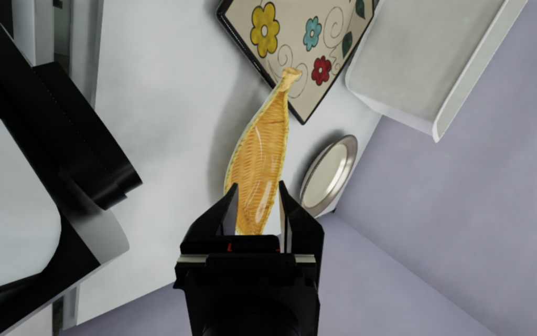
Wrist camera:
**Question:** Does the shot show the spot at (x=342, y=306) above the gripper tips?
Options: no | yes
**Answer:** no

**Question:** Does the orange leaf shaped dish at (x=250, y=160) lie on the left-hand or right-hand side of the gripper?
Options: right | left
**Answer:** left

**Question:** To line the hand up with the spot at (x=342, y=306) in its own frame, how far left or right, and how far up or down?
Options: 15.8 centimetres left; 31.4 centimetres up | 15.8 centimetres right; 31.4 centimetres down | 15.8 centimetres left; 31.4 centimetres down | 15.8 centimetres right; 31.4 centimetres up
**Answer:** 15.8 centimetres right; 31.4 centimetres down

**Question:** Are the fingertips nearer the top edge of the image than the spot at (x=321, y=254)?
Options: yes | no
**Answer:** yes

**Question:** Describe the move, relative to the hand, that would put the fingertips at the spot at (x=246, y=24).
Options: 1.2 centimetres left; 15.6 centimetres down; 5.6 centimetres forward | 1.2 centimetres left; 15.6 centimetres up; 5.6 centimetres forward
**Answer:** 1.2 centimetres left; 15.6 centimetres up; 5.6 centimetres forward

